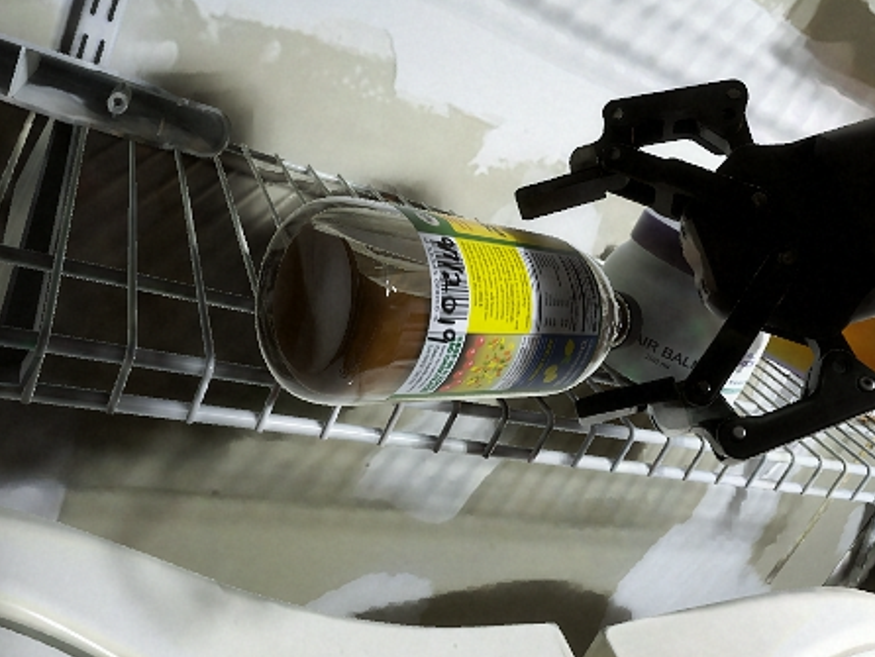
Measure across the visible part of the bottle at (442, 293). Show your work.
True span ≈ 6.5 cm
Edges: (442, 213), (442, 400)
Span in pixels = 400 - 213 = 187 px
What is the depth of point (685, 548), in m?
1.009
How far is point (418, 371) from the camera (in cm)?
23.4
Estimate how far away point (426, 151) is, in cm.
60.9
